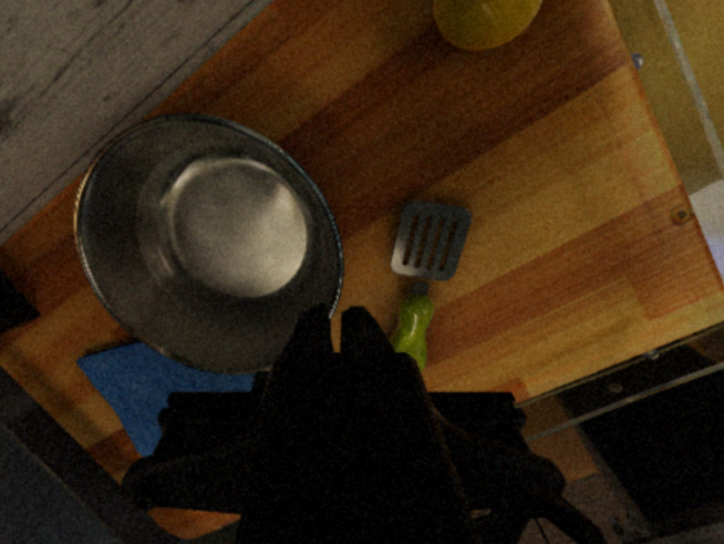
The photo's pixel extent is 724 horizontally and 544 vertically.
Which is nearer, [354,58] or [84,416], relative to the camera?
[354,58]

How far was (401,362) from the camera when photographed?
2.90 inches

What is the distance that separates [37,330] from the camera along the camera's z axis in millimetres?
224

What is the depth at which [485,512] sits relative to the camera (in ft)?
2.414

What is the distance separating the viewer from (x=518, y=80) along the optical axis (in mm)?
174

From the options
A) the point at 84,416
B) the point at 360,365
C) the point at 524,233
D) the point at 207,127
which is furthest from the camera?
the point at 84,416

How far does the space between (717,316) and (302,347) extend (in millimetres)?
214

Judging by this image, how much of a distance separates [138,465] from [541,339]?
199 millimetres

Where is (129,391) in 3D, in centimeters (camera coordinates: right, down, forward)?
(-15.2, 7.8, 23.0)

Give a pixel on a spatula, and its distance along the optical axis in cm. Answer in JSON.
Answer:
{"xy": [459, 215], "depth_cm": 18.6}

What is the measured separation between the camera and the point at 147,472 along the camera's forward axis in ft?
0.260

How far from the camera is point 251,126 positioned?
0.182 metres

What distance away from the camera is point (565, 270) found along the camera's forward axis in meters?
0.202

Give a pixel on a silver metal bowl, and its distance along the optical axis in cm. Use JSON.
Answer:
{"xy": [167, 244], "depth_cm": 20.0}

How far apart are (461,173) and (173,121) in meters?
0.129

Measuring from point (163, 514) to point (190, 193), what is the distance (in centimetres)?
25.0

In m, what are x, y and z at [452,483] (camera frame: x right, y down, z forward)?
(0.011, 0.028, 0.051)

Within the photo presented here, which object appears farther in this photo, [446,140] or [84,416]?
[84,416]

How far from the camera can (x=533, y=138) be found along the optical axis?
182 mm
